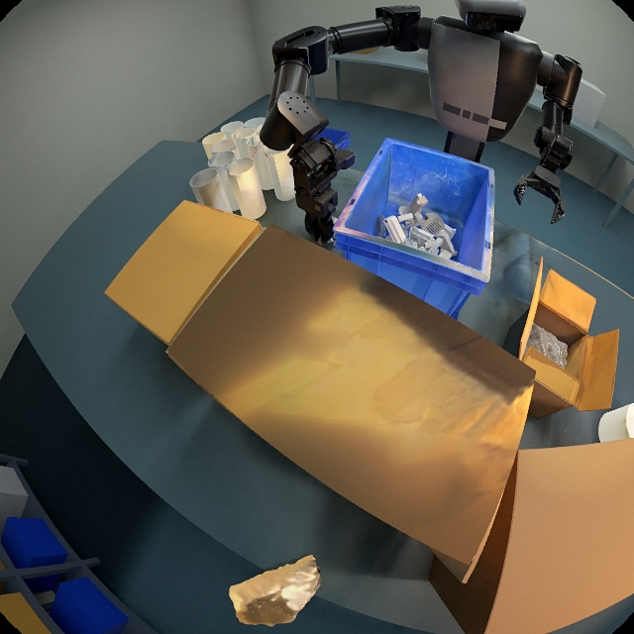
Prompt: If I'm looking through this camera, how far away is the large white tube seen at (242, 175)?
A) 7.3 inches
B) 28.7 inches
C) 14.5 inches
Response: B

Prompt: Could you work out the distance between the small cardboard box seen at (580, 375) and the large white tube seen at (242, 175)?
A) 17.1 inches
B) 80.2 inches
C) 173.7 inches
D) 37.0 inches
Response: D

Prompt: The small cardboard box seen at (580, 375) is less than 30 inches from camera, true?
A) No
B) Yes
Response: B

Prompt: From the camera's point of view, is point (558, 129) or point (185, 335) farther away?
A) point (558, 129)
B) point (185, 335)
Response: A

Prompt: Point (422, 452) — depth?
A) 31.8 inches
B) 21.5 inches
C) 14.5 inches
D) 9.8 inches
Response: D

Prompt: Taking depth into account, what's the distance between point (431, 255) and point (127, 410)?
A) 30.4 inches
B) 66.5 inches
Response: A

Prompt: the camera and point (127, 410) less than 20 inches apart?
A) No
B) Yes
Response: A

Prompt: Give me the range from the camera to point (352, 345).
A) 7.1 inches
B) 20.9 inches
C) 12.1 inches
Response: C

